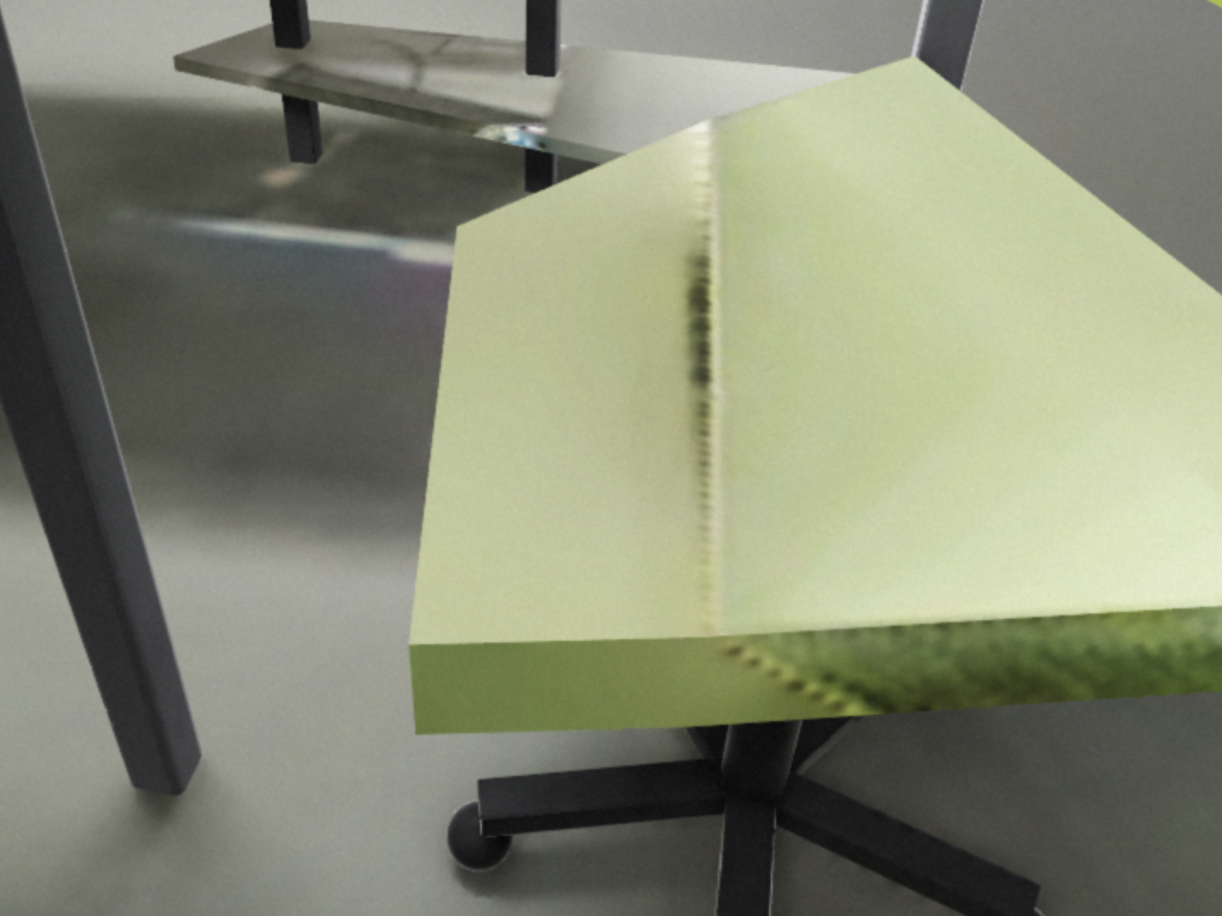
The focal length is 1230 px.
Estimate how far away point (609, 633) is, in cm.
49.5
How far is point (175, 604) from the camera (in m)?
1.102
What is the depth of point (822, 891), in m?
0.897
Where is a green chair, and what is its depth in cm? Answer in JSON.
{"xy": [634, 392], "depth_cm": 61.4}
